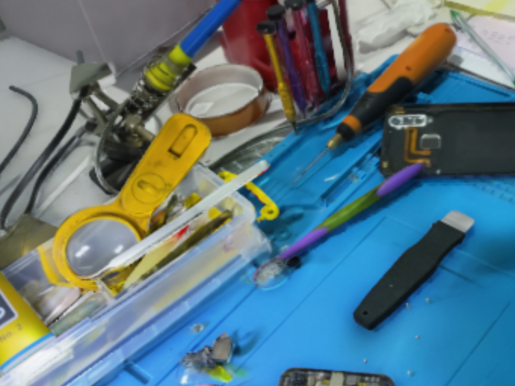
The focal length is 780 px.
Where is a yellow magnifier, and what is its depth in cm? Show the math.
Location: (97, 232)
Edge pixels: (62, 275), (199, 120)
Size in pixels = √((199 − 62)² + (275 − 120)²) = 207 px
Physical size ≈ 14.9 cm
Distance = focal length × physical size / size in pixels = 780 × 14.9 / 207 = 56.1 cm
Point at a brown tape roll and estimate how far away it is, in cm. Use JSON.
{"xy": [222, 71], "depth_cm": 73.6}
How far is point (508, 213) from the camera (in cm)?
57.9
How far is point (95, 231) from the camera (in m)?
0.551
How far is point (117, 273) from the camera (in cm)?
54.6
